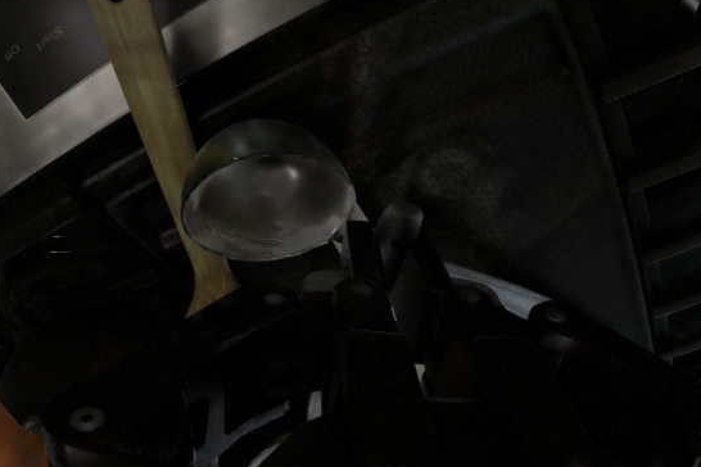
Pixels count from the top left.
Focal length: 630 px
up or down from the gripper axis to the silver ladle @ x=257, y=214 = down
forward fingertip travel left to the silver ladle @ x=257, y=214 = 0.103 meters
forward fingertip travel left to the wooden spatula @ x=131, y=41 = 0.081 meters
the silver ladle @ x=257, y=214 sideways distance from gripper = left 0.038 meters
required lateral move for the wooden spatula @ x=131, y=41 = left
